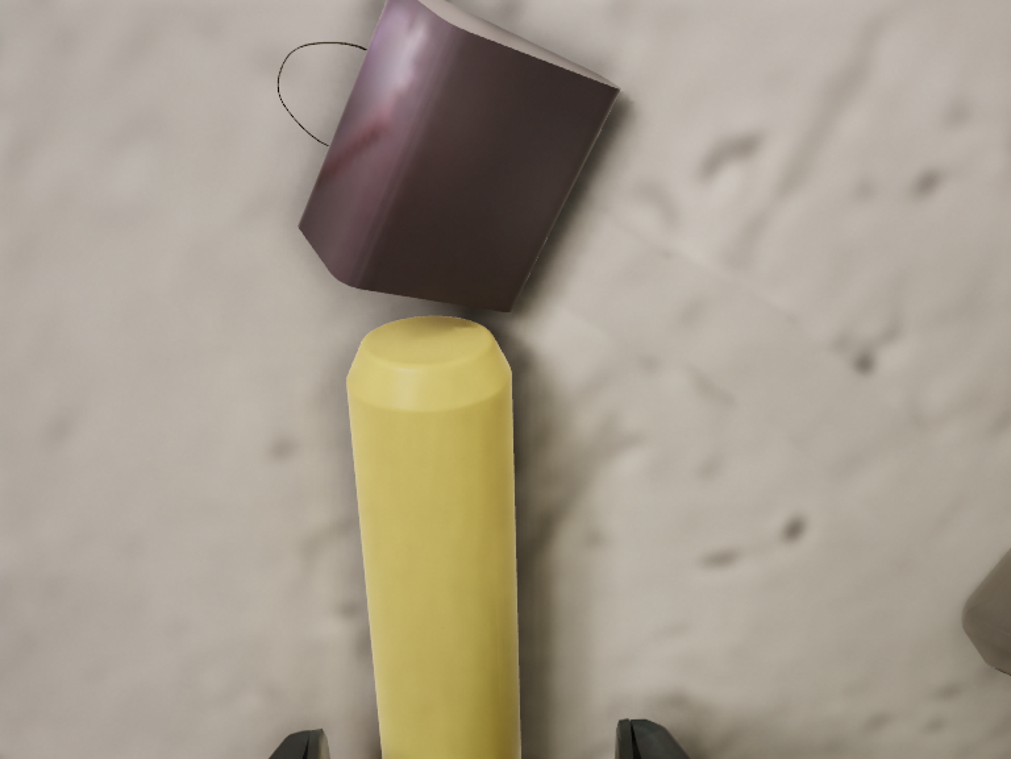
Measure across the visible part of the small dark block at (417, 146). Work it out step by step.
Real span ≈ 2.0 cm
Edge pixels: (350, 287), (480, 17)
Span in pixels = √((480 - 350)² + (287 - 17)²) = 300 px
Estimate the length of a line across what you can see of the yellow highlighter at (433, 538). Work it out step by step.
Real span ≈ 1.2 cm
Edge pixels: (362, 540), (515, 536)
Span in pixels = √((515 - 362)² + (540 - 536)²) = 153 px
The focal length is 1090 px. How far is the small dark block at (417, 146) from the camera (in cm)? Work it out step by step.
Depth = focal length × real span / span in pixels = 1090 × 2.0 / 300 = 7.3 cm
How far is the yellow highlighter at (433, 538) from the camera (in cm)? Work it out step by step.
Depth = focal length × real span / span in pixels = 1090 × 1.2 / 153 = 8.5 cm
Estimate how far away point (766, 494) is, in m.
0.10
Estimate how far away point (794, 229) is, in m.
0.09
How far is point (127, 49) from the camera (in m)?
0.08
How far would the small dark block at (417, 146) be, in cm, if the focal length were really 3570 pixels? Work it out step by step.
Depth = focal length × real span / span in pixels = 3570 × 2.0 / 300 = 23.8 cm
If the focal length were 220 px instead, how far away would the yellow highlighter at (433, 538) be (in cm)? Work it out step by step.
Depth = focal length × real span / span in pixels = 220 × 1.2 / 153 = 1.7 cm
